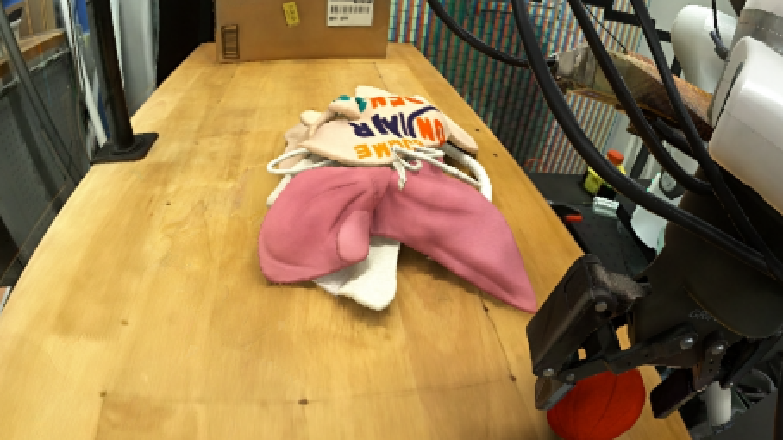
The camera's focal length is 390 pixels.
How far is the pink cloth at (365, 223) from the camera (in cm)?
33.7
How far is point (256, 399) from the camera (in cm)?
23.2
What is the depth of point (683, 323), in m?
0.122
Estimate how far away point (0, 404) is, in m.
0.175
